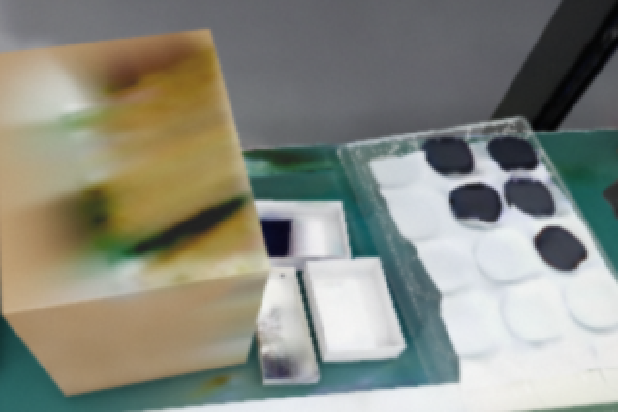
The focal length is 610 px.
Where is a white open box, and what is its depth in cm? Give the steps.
Position in the image: (363, 296)
Opposite edges: (342, 259), (364, 359)
Apparent size = sqrt((364 - 342)^2 + (359 - 259)^2) = 102 px
True size ≈ 14.6 cm
Depth = focal length * true size / apparent size = 610 * 14.6 / 102 = 87.3 cm
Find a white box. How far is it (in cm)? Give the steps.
Position in the image: (314, 225)
Opposite edges: (298, 201), (307, 260)
Apparent size = sqrt((307 - 298)^2 + (260 - 201)^2) = 60 px
True size ≈ 9.0 cm
Depth = focal length * true size / apparent size = 610 * 9.0 / 60 = 91.5 cm
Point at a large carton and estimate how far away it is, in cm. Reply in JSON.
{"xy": [119, 176], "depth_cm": 57.6}
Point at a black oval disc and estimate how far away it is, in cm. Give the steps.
Position in the image: (558, 256)
Opposite edges: (541, 230), (577, 266)
Apparent size = sqrt((577 - 541)^2 + (266 - 230)^2) = 51 px
True size ≈ 7.3 cm
Depth = focal length * true size / apparent size = 610 * 7.3 / 51 = 87.3 cm
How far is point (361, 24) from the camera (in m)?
2.27
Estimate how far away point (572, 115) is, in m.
2.12
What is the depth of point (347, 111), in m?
2.07
